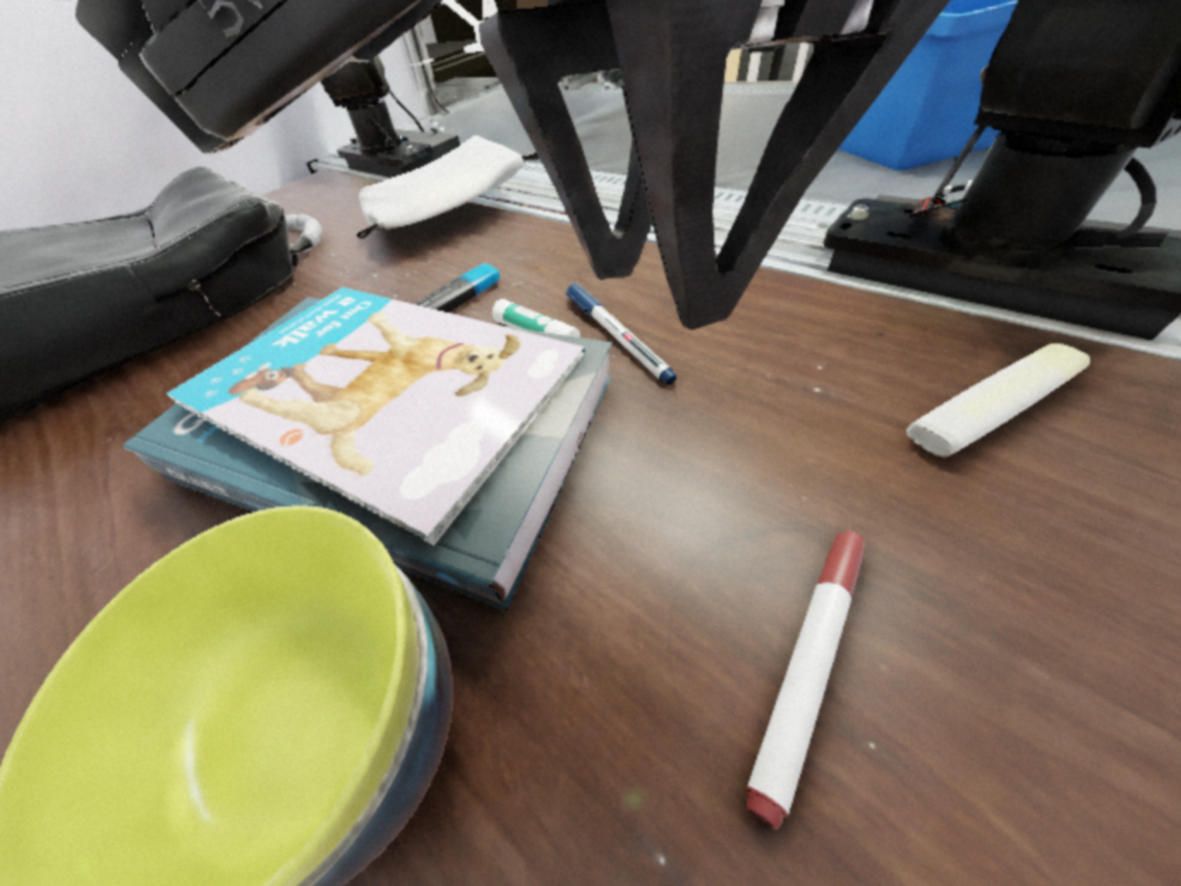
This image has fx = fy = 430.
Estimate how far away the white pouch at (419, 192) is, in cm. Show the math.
Real span ≈ 18.6 cm
Edges: (365, 218), (511, 150)
Span in the image = √((511 − 365)² + (218 − 150)²) = 161 px
Distance = focal length × real span / span in the image = 430 × 18.6 / 161 = 49.7 cm
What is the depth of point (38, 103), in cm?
58.7
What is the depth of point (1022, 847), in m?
0.14
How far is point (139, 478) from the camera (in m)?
0.32
